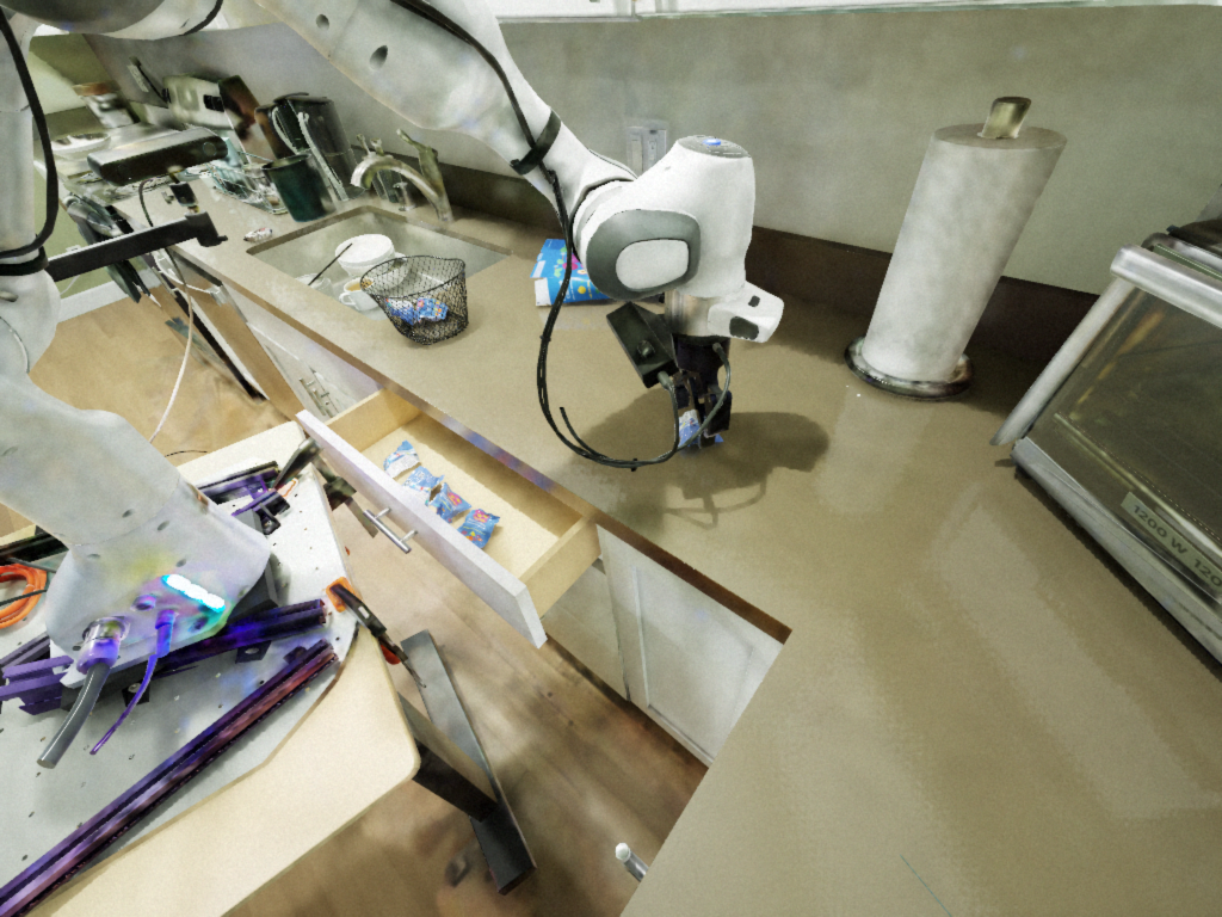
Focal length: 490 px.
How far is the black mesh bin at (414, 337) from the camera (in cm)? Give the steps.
Actual span ~ 17.4 cm
Edge pixels: (376, 302), (466, 297)
Span in pixels = sqrt((466 - 376)**2 + (302 - 297)**2) = 90 px
Depth = focal length * actual span / span in pixels = 490 * 17.4 / 90 = 94.7 cm
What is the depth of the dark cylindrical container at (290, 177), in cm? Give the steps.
Actual span ~ 19.6 cm
Edge pixels: (284, 157), (313, 220)
Span in pixels = sqrt((313 - 284)**2 + (220 - 157)**2) = 69 px
Depth = focal length * actual span / span in pixels = 490 * 19.6 / 69 = 139.2 cm
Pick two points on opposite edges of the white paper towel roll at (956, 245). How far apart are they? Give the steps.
Actual span ~ 13.3 cm
Edge pixels: (903, 220), (1003, 269)
Span in pixels = sqrt((1003 - 903)**2 + (269 - 220)**2) = 111 px
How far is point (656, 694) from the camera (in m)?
1.045
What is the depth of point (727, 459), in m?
0.669
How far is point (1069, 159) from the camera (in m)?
0.619
